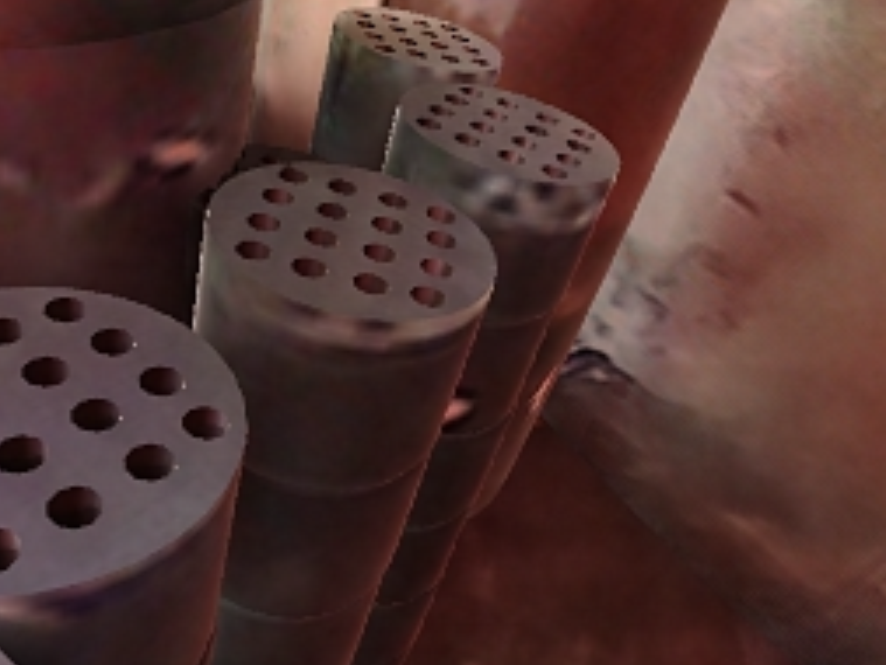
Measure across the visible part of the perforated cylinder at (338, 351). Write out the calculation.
True size ≈ 12.1 cm
Edge pixels: (324, 489), (358, 168)
Size in pixels = √((358 - 324)² + (489 - 168)²) = 323 px
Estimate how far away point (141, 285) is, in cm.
37.3
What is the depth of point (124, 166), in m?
0.328
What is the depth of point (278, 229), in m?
0.263
